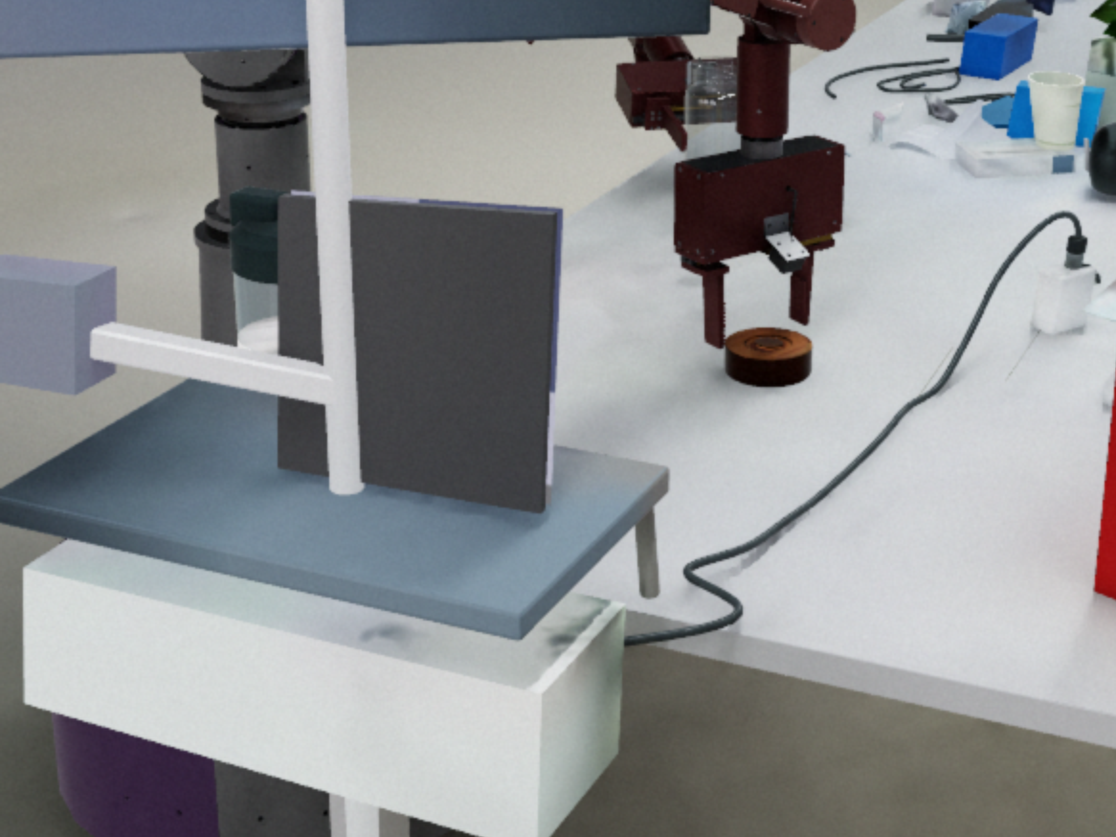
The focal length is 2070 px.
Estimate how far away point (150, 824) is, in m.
2.285
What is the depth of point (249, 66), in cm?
218.6
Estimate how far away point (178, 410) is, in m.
1.456
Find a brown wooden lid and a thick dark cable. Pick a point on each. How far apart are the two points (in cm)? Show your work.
Brown wooden lid: at (743, 353), depth ~ 185.3 cm
Thick dark cable: at (871, 449), depth ~ 171.7 cm
Difference across the image ~ 12.8 cm
Depth difference = 185.3 - 171.7 = 13.6 cm
Straight-line distance = sqrt(difference across the image**2 + depth difference**2) = sqrt(12.8**2 + 13.6**2) = 18.7 cm
